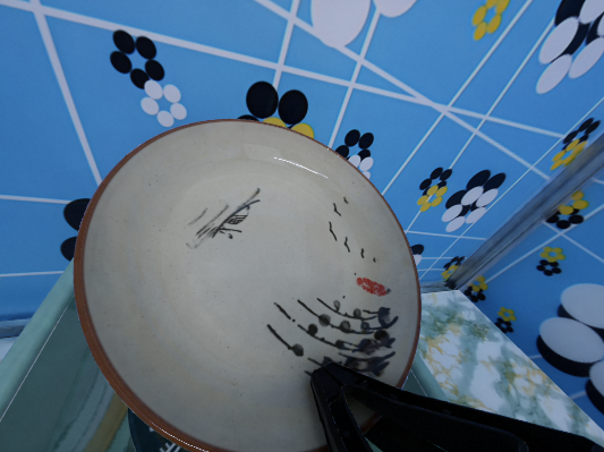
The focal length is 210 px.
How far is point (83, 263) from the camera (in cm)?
7.5
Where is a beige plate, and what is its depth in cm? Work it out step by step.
Pixel: (206, 304)
Opposite edges: (73, 285), (420, 285)
Size in the image = 420 − 73 = 347 px
Actual size ≈ 16.9 cm
Distance from the camera = focal length × actual size / size in the image = 210 × 16.9 / 347 = 10.2 cm
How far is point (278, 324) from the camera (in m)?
0.11
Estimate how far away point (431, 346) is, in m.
0.39
